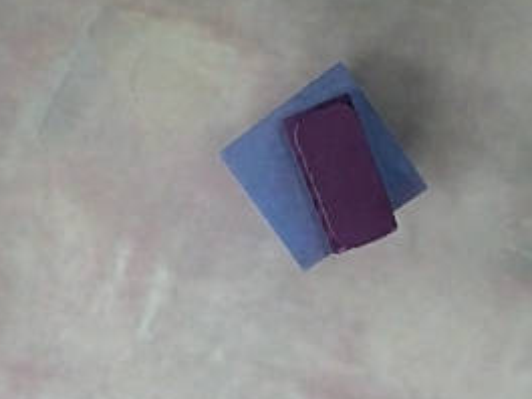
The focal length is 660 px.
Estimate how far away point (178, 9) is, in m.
0.356
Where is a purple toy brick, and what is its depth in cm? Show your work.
Location: (325, 140)
Opposite edges: (314, 106), (368, 243)
Size in the image = sqrt((368 - 314)^2 + (243 - 106)^2) = 147 px
Actual size: about 6.2 cm
Depth = focal length * actual size / size in the image = 660 * 6.2 / 147 = 27.8 cm
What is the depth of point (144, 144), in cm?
37.3
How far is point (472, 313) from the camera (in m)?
0.381
